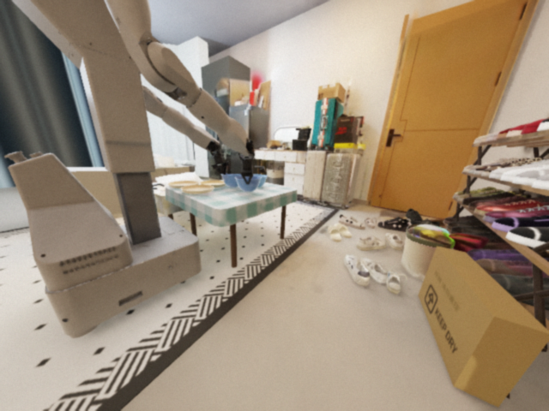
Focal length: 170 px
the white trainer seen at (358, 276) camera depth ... 37.3 in
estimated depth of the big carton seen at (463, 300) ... 22.6 in
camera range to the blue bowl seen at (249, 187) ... 40.6 in
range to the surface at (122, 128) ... 26.2 in
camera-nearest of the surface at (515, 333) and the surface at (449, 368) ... the surface at (515, 333)
